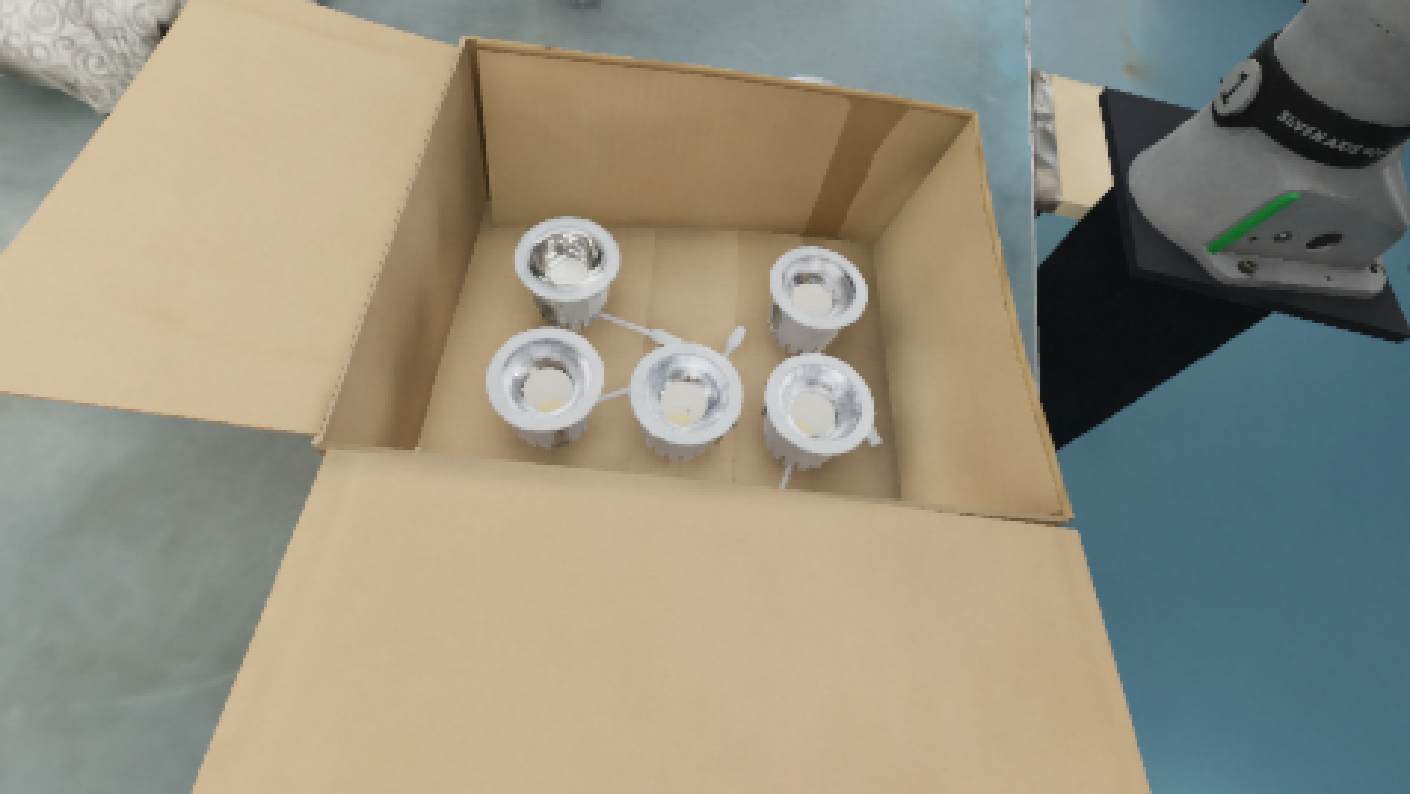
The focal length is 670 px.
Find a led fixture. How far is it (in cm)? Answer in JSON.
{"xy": [561, 285], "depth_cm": 43.3}
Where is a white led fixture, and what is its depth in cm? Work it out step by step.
Position in the image: (819, 306)
Opposite edges: (773, 334), (847, 260)
Span in pixels = √((847 - 773)² + (334 - 260)²) = 105 px
True span ≈ 7.1 cm
Depth = focal length × true span / span in pixels = 670 × 7.1 / 105 = 45.3 cm
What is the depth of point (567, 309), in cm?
43.0
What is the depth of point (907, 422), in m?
0.431
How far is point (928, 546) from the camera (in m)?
0.278
